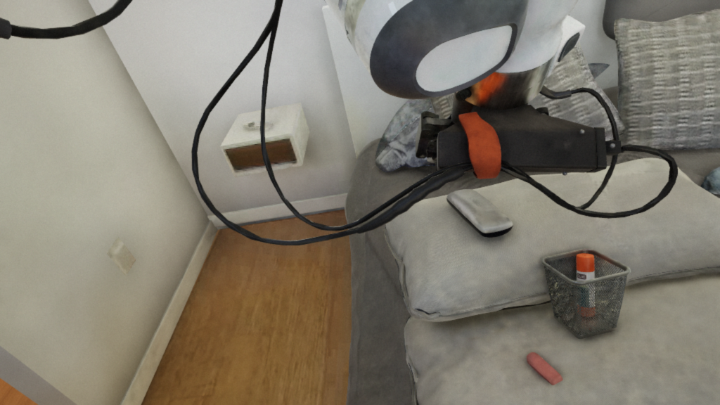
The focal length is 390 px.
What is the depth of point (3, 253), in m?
1.07
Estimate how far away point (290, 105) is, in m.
1.80
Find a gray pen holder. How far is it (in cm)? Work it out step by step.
Pixel: (586, 329)
Edge pixels: (581, 248), (601, 333)
Size in the image = sqrt((601 - 581)^2 + (333 - 248)^2) = 87 px
Physical size: about 13.9 cm
Depth = focal length * physical size / size in the image = 390 * 13.9 / 87 = 62.3 cm
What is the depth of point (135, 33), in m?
1.62
